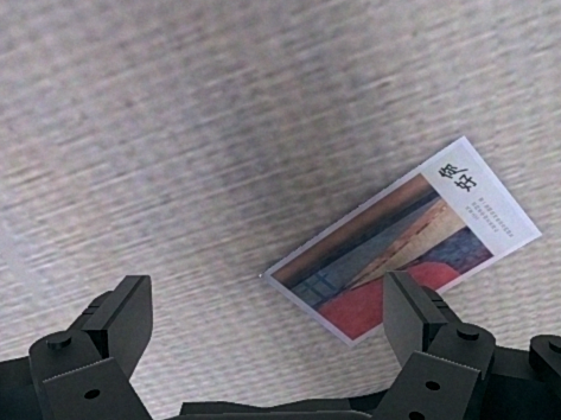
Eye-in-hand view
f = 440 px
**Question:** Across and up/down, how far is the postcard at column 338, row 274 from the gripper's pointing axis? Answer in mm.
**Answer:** Right 41mm, then down 38mm

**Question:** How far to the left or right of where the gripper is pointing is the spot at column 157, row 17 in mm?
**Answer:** Left 47mm

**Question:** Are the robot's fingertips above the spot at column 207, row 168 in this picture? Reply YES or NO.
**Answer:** NO

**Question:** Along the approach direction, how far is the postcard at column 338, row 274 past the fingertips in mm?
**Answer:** ~109mm

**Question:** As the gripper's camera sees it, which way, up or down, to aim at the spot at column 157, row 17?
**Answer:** Up

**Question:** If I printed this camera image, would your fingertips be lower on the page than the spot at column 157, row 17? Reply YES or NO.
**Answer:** YES

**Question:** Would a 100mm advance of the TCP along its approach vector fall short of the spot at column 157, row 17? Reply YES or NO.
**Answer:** NO

